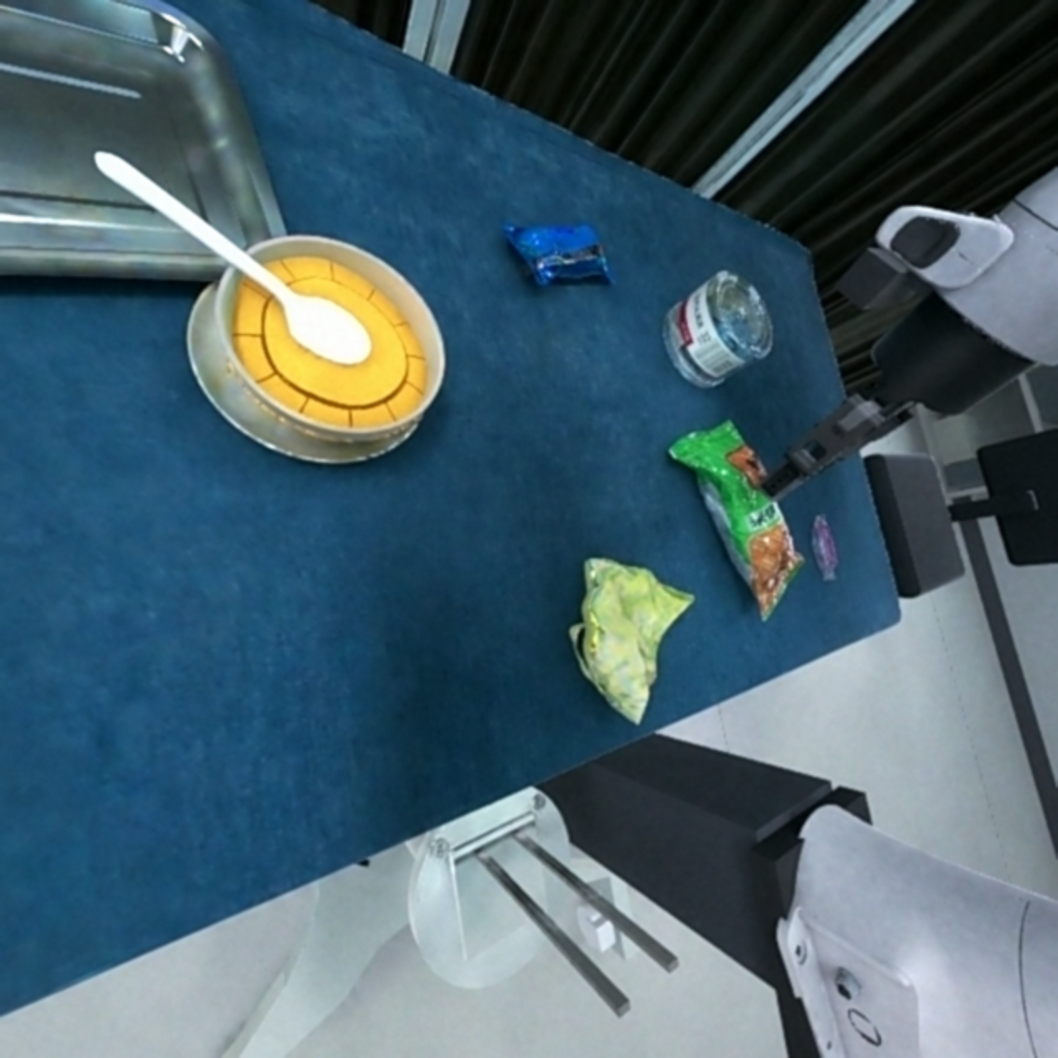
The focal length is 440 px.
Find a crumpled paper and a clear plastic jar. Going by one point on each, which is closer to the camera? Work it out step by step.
Crumpled paper: pixel (624, 615), depth: about 34.6 cm
Clear plastic jar: pixel (701, 339), depth: about 44.8 cm
Compare the depths: 34.6 < 44.8
Closer: crumpled paper
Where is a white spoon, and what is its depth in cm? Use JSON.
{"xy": [333, 329], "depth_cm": 25.5}
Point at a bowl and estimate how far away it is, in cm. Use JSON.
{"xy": [419, 319], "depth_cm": 28.3}
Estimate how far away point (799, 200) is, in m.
0.68
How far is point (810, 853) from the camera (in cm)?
39.9
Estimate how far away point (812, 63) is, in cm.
56.5
